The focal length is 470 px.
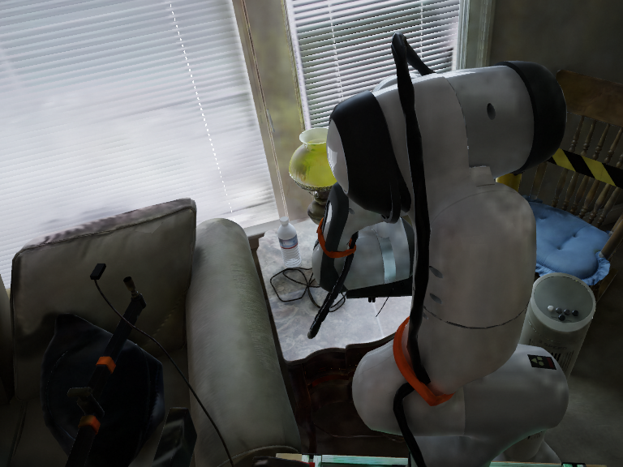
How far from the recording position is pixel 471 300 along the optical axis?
39.7cm

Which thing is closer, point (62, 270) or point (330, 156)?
point (330, 156)

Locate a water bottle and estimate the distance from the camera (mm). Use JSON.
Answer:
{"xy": [292, 242], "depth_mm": 1552}

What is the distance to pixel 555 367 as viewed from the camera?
537 millimetres

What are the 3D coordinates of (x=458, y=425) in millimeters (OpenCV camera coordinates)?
(169, 220, 535)

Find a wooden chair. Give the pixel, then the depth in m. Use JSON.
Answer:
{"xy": [599, 108], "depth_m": 1.743}

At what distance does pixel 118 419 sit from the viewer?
3.730 feet

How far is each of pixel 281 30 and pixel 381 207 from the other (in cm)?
125.9

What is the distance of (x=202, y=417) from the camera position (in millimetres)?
1077

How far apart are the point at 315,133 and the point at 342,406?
104.1 centimetres

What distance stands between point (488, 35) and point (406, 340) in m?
1.527

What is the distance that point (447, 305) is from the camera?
412mm

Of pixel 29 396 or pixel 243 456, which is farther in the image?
pixel 29 396

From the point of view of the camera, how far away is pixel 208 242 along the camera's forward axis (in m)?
1.549

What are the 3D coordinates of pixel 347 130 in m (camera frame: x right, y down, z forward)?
(0.030, -0.086, 0.393)

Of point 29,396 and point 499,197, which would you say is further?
point 29,396

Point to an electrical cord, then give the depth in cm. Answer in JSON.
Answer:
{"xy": [307, 284], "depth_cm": 152.7}

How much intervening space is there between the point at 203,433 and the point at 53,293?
1.995 ft

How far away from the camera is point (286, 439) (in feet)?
3.395

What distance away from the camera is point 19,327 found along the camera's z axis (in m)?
1.329
